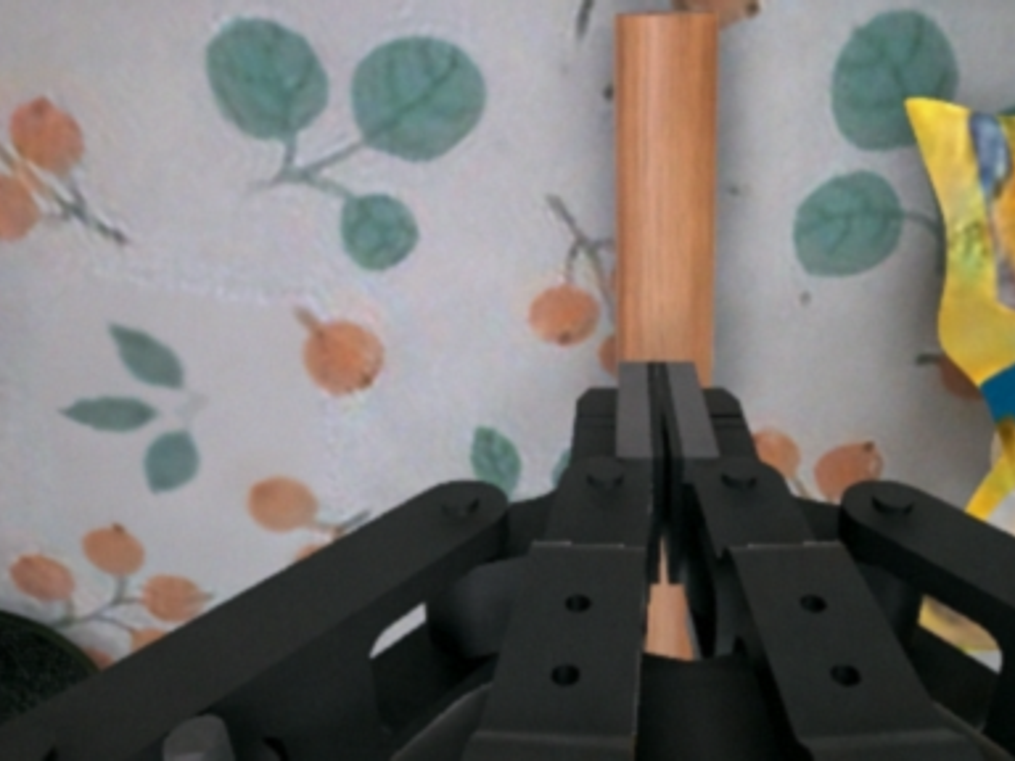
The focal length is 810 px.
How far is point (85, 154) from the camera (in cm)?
22.5
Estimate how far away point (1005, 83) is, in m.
0.215
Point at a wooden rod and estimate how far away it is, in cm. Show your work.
Location: (672, 289)
Endpoints: (615, 199), (715, 199)
Apparent size = 715 - 615 = 100 px
Physical size ≈ 2.6 cm
Distance = focal length × physical size / apparent size = 810 × 2.6 / 100 = 21.1 cm
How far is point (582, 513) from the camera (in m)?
0.098
